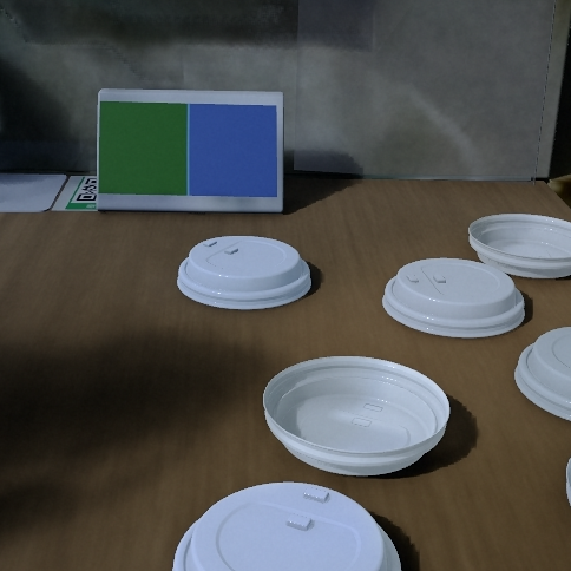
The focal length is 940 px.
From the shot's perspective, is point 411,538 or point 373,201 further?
point 373,201

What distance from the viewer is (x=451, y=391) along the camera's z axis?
461 mm

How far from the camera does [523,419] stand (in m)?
0.439

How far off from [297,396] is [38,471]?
12.2 cm

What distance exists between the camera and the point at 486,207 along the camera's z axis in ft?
2.368

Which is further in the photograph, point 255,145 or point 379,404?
point 255,145

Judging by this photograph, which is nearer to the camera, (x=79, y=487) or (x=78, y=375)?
(x=79, y=487)

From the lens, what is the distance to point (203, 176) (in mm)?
686

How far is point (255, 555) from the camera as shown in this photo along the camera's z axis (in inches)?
12.60

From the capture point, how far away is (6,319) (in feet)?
1.712

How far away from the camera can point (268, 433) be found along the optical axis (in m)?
0.422

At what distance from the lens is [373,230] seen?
66.7 centimetres

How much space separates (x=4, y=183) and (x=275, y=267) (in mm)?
294

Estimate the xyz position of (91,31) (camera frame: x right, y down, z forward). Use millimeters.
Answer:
(-150, -196, 726)

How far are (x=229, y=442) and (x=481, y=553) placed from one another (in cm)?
12.0

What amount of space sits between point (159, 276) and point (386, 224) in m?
0.183

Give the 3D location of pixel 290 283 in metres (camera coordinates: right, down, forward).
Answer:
(0.003, -0.001, 0.552)
